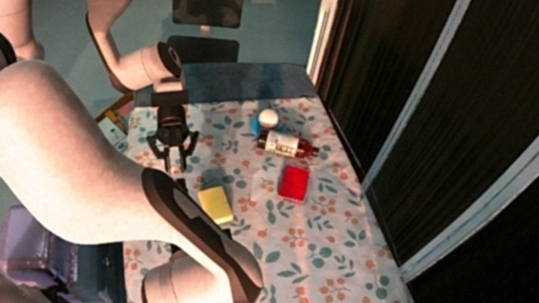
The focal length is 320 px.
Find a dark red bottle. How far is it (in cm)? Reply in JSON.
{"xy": [275, 138], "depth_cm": 97.3}
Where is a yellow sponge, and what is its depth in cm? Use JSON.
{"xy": [209, 204], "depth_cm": 81.3}
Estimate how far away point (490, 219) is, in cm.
59.7
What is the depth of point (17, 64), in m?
0.190
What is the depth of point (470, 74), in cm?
72.4
